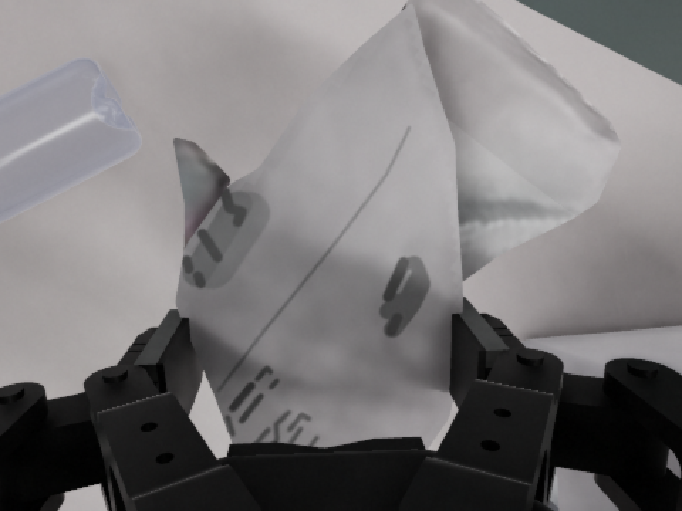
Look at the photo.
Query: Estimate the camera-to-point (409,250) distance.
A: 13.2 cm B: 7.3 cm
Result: A: 13.2 cm
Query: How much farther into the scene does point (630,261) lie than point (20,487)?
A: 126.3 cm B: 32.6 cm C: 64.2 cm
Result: B: 32.6 cm
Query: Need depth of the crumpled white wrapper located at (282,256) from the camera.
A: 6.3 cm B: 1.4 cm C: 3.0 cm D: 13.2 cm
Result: D: 13.2 cm
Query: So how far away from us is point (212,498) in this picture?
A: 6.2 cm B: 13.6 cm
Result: A: 6.2 cm
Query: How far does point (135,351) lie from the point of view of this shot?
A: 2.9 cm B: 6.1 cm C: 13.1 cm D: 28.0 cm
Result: C: 13.1 cm
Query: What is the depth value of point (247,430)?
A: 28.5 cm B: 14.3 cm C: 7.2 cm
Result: B: 14.3 cm
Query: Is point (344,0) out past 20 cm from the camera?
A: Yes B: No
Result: A: Yes
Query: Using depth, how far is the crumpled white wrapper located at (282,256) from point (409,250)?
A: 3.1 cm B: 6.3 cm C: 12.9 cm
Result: A: 3.1 cm
